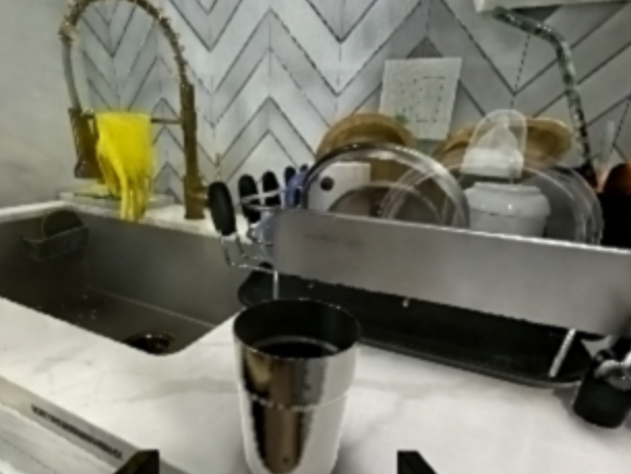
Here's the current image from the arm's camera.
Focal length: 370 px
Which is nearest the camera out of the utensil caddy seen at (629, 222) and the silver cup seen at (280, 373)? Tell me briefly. The silver cup.
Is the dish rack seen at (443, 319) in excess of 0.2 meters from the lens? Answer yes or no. Yes
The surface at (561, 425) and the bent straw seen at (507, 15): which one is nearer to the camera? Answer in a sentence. The surface at (561, 425) is nearer.
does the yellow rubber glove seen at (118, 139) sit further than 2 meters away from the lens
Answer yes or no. No
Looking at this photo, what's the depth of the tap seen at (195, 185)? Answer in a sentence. The camera is 0.829 meters from the tap seen at (195, 185).
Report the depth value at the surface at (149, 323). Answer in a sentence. That's 0.837 meters.
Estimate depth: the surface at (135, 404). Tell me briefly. Roughly 0.255 meters from the viewpoint.
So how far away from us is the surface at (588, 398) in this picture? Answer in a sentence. It's roughly 0.271 meters from the lens.
